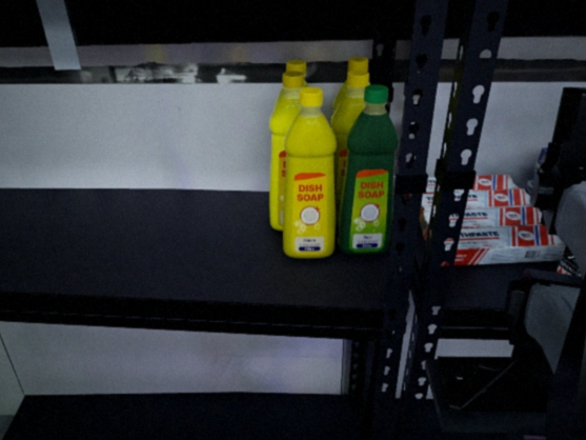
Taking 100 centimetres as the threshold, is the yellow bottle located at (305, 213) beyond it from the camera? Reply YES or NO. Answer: NO
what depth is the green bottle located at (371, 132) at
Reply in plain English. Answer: Around 74.2 centimetres.
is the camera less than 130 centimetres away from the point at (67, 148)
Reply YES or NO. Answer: YES
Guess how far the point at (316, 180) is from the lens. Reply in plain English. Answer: Somewhere near 77.1 centimetres.
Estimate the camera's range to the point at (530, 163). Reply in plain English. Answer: It's roughly 101.8 centimetres from the lens.
